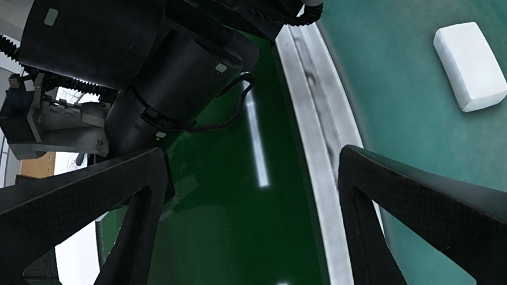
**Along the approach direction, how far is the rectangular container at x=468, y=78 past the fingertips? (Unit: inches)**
Looks like 1.4 in.

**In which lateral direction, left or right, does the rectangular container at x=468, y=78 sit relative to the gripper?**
right

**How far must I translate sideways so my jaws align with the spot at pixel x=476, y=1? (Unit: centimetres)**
From here, 18.5 cm right.

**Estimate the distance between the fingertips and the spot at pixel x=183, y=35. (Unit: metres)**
Looks like 0.075 m.

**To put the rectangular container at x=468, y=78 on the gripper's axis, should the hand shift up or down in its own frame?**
Shift up.

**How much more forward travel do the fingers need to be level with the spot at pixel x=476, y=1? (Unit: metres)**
0.081 m more.

